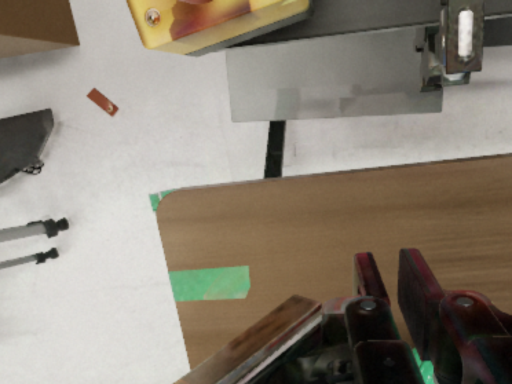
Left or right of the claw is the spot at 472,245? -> right
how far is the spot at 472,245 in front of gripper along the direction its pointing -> 0.135 meters
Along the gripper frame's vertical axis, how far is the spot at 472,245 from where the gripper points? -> down by 0.045 meters
